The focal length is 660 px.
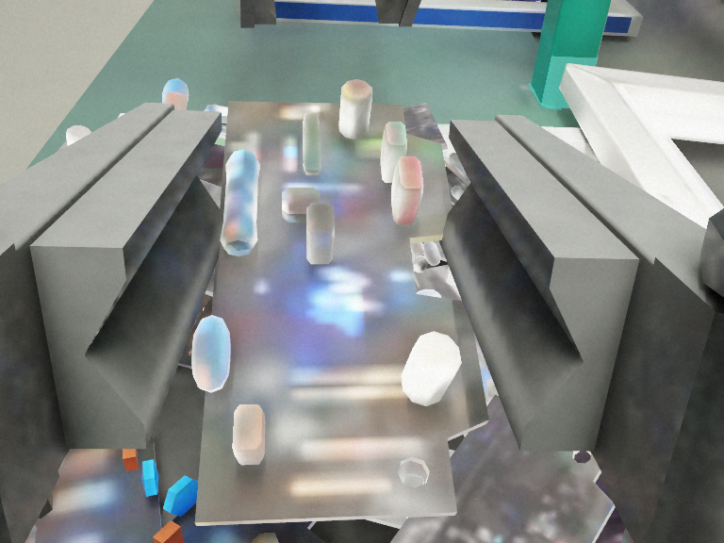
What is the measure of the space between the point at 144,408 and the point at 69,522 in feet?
0.47

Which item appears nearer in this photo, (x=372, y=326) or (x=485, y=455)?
(x=372, y=326)

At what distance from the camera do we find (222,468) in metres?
0.09

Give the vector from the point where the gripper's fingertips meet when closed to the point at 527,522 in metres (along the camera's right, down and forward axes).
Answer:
(0.042, 0.072, 0.039)

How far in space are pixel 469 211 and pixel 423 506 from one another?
0.05 meters

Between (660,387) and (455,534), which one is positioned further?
(455,534)

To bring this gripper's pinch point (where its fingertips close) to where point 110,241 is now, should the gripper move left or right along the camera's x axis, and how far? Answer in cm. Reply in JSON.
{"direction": "left", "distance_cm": 1.7}

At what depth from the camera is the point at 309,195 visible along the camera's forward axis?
0.11 m

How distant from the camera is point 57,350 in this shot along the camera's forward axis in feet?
0.19

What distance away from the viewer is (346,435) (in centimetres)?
9.1

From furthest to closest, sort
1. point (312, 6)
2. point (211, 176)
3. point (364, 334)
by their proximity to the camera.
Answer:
point (312, 6), point (211, 176), point (364, 334)

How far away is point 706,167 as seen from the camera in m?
0.45

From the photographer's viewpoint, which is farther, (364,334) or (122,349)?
(364,334)

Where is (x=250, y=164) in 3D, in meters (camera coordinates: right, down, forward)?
(-0.018, -0.018, 0.110)

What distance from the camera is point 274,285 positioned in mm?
103

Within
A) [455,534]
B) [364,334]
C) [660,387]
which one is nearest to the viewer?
[660,387]

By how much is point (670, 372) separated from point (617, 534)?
0.503 feet

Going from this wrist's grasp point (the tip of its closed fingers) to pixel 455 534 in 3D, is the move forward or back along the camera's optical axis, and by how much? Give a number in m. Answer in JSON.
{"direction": "forward", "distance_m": 0.043}

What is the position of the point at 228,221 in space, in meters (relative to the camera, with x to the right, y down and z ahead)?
(-0.021, -0.008, 0.103)

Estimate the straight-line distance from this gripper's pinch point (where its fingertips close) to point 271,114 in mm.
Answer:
23

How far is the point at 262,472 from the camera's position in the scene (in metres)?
0.09

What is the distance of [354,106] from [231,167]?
0.95 inches

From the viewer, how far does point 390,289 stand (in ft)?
0.34

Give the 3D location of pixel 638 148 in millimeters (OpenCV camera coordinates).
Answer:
(155, -69, 371)

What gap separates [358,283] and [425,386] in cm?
2.3

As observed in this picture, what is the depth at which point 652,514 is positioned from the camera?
2.14 inches

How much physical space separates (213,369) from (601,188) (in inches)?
2.03
